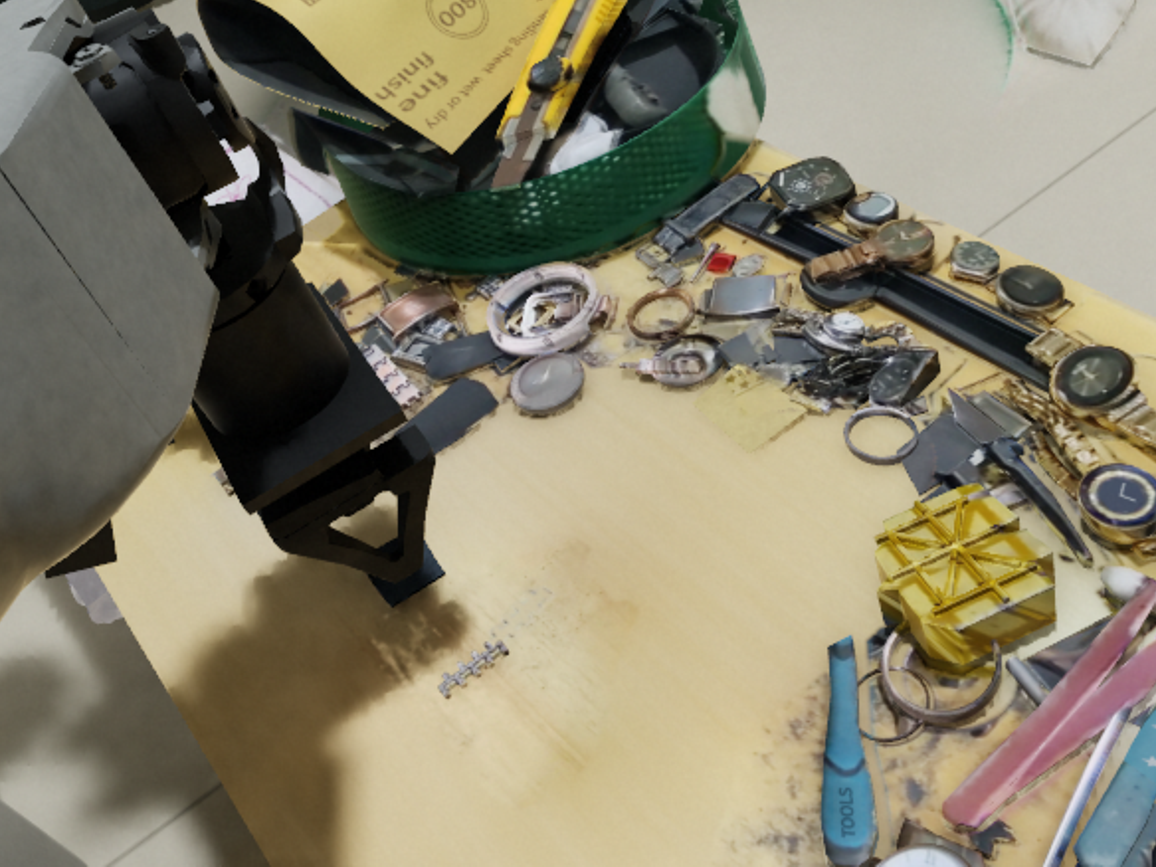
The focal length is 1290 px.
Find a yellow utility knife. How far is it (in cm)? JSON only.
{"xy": [539, 107], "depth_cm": 71.1}
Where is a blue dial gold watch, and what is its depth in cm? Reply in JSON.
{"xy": [1129, 515], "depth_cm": 51.5}
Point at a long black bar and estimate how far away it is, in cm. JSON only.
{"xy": [992, 329], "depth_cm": 61.6}
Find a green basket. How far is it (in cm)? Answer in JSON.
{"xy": [561, 202], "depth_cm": 69.8}
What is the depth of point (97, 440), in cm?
32.2
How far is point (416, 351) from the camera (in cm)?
69.2
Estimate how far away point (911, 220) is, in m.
0.668
